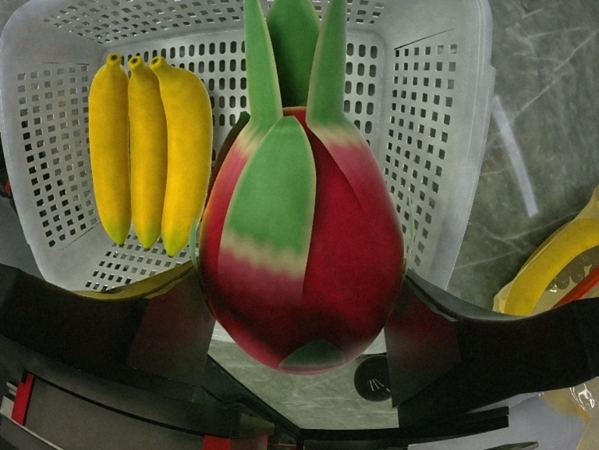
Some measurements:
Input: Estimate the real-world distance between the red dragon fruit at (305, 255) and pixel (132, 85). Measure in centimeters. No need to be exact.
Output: Roughly 20 centimeters in a straight line.
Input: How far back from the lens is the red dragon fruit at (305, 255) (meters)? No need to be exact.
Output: It's about 0.08 meters away.
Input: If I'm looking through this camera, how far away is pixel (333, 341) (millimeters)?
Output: Pixel (333, 341) sits about 96 millimeters away.
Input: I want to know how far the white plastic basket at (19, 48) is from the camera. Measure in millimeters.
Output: 143 millimeters.
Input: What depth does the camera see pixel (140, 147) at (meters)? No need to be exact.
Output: Maybe 0.23 meters.
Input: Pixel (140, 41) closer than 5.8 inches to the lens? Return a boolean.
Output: false
